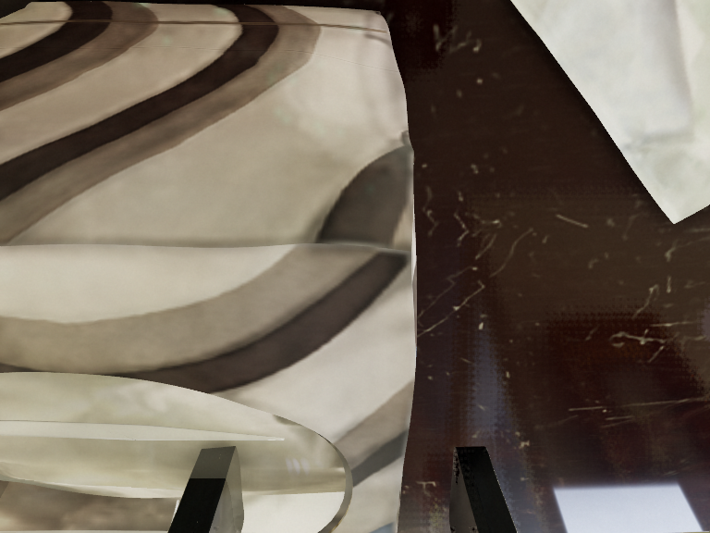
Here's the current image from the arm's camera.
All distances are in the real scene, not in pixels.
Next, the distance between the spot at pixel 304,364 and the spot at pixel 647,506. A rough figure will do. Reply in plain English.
Around 15 inches.
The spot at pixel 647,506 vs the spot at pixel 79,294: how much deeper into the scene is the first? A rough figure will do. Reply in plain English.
I'd say 11 inches.
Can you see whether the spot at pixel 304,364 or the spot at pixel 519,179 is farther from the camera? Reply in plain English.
The spot at pixel 519,179 lies farther out.
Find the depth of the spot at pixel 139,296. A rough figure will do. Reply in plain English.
Maybe 3 inches.
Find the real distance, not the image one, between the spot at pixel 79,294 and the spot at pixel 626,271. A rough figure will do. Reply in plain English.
Roughly 9 inches.
